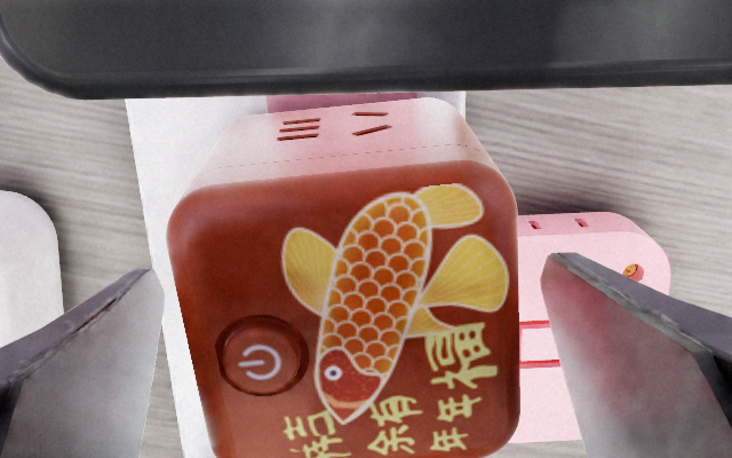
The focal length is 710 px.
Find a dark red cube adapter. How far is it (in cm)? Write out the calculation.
Position in the image: (412, 226)
Opposite edges: (173, 281), (518, 276)
Span in the image = √((518 − 173)² + (281 − 276)²) = 345 px
Actual span ≈ 5.5 cm
Depth = focal length × actual span ÷ span in the image = 710 × 5.5 ÷ 345 = 11.3 cm
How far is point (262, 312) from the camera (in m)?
0.115
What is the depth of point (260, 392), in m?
0.119
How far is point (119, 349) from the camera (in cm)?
12.7
